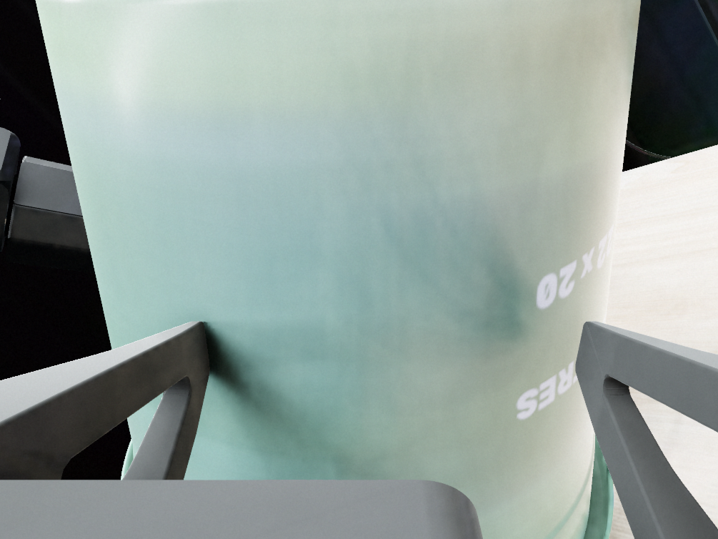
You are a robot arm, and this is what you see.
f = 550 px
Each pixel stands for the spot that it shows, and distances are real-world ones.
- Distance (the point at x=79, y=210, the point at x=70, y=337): 76.1 cm
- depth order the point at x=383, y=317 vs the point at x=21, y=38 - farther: the point at x=21, y=38
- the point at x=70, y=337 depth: 112.9 cm
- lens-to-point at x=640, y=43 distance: 143.3 cm
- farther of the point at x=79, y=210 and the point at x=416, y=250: the point at x=79, y=210
